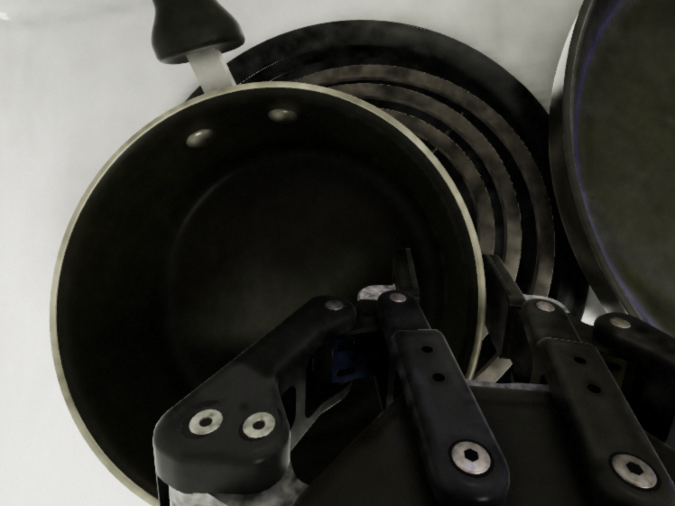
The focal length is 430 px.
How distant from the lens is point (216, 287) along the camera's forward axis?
0.682 feet

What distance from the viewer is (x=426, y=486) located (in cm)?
7.7

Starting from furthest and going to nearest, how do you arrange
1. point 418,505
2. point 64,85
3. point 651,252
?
point 64,85 > point 651,252 > point 418,505

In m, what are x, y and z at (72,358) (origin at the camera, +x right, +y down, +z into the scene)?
(-0.085, 0.031, 0.152)

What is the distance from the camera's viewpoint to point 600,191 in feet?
0.623

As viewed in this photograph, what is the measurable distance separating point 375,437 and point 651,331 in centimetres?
8.2

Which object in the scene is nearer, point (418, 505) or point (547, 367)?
point (418, 505)

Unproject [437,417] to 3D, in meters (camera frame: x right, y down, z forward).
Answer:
(0.018, 0.027, 0.081)

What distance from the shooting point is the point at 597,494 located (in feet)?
0.238

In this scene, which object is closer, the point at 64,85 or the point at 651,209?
the point at 651,209

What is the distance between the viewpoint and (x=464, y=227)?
139 mm

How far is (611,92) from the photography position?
0.190 m

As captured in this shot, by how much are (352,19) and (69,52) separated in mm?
162

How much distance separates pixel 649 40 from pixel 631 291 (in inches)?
4.78

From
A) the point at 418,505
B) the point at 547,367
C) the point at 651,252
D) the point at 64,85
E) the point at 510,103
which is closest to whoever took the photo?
the point at 418,505

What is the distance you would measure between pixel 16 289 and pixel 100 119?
0.312ft

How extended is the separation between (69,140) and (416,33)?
197 mm

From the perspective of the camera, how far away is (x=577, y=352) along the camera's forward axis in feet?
0.327

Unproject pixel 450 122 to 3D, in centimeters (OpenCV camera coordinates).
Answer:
(5.6, -6.6, 20.3)

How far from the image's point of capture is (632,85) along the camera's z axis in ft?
0.622

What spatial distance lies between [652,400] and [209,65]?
0.578ft

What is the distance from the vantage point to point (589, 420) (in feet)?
0.268

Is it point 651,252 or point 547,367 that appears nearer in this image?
point 547,367
